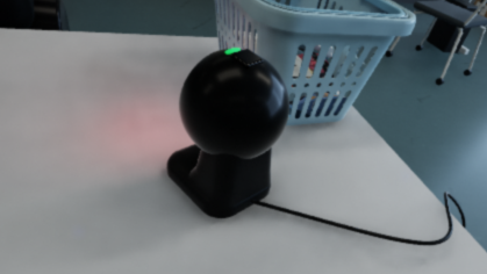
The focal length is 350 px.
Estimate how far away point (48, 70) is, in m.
0.47
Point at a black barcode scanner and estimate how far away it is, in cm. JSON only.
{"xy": [231, 89], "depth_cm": 26.6}
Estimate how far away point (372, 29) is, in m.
0.39
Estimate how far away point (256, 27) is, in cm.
39.0
